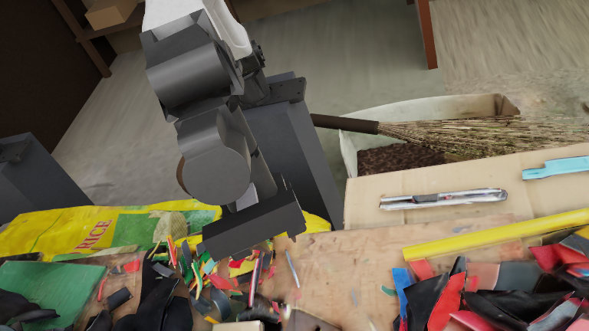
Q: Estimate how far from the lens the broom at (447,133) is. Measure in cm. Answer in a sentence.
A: Looking through the camera, the broom at (447,133) is about 149.3 centimeters away.
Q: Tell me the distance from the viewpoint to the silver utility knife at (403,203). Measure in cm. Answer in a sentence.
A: In camera coordinates, the silver utility knife at (403,203) has a depth of 64.2 centimeters.
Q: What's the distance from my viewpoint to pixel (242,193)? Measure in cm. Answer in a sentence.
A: The estimated depth of pixel (242,193) from the camera is 41.4 centimeters.
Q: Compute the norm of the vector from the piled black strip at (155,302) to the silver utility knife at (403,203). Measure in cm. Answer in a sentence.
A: The straight-line distance between the piled black strip at (155,302) and the silver utility knife at (403,203) is 35.1 centimeters.
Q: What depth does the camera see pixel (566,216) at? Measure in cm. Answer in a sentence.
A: In camera coordinates, pixel (566,216) has a depth of 54.6 centimeters.
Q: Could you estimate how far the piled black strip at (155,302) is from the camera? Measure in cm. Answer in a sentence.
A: The camera depth at the piled black strip at (155,302) is 62.9 centimeters.
